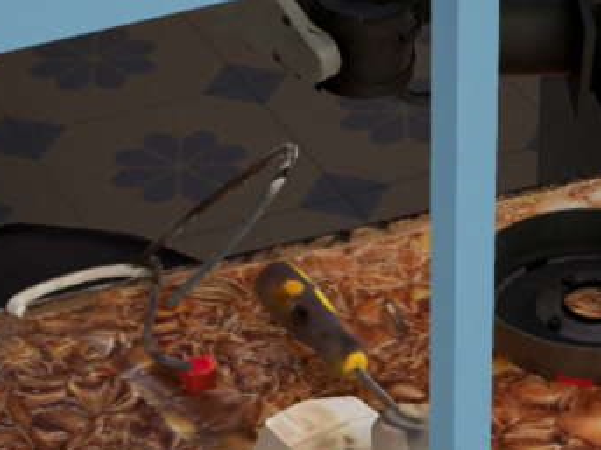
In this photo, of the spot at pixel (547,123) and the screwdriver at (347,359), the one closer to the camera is the screwdriver at (347,359).
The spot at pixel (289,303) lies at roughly 1.55 m from the camera.
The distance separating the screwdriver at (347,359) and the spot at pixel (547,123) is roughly 0.90 m.
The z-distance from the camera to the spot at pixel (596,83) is 1.50 m.
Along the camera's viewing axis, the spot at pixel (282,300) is 1.55 m out.
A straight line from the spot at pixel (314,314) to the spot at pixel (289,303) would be 0.02 m long.
